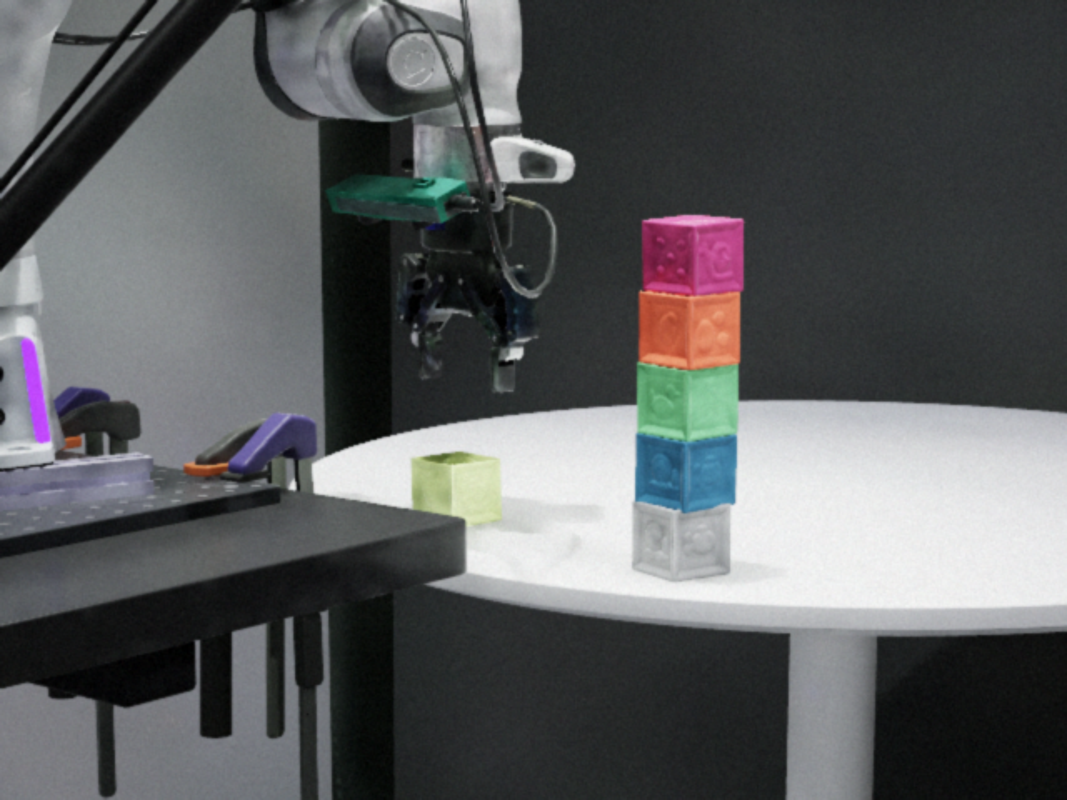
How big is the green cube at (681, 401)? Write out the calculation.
Actual size ≈ 7.6 cm
Endpoints: (636, 401), (738, 401)
Apparent size = 738 - 636 = 102 px
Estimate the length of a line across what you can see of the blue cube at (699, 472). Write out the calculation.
Actual size ≈ 7.6 cm
Endpoints: (635, 472), (736, 472)
Apparent size = 736 - 635 = 101 px
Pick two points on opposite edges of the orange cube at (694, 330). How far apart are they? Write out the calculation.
Actual size ≈ 7.4 cm
Endpoints: (640, 329), (739, 331)
Apparent size = √((739 - 640)² + (331 - 329)²) = 99 px
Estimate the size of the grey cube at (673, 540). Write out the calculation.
Actual size ≈ 7.5 cm
Endpoints: (631, 540), (729, 540)
Apparent size = 729 - 631 = 98 px
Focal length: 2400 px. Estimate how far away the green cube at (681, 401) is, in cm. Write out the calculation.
Depth = focal length × actual size / apparent size = 2400 × 7.6 / 102 = 178.8 cm
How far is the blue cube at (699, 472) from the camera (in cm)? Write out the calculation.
Depth = focal length × actual size / apparent size = 2400 × 7.6 / 101 = 180.6 cm
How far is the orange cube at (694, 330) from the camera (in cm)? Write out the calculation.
Depth = focal length × actual size / apparent size = 2400 × 7.4 / 99 = 179.4 cm
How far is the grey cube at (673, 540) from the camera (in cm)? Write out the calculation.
Depth = focal length × actual size / apparent size = 2400 × 7.5 / 98 = 183.7 cm
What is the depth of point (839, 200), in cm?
290.7
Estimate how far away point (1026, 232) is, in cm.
275.0
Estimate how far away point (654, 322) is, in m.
1.783
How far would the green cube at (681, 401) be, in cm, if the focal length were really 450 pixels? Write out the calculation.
Depth = focal length × actual size / apparent size = 450 × 7.6 / 102 = 33.5 cm
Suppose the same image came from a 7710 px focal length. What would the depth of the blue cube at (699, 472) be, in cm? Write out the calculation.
Depth = focal length × actual size / apparent size = 7710 × 7.6 / 101 = 580.2 cm
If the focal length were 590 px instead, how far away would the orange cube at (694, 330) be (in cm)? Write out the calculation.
Depth = focal length × actual size / apparent size = 590 × 7.4 / 99 = 44.1 cm
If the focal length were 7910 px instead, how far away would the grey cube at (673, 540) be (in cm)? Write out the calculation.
Depth = focal length × actual size / apparent size = 7910 × 7.5 / 98 = 605.4 cm
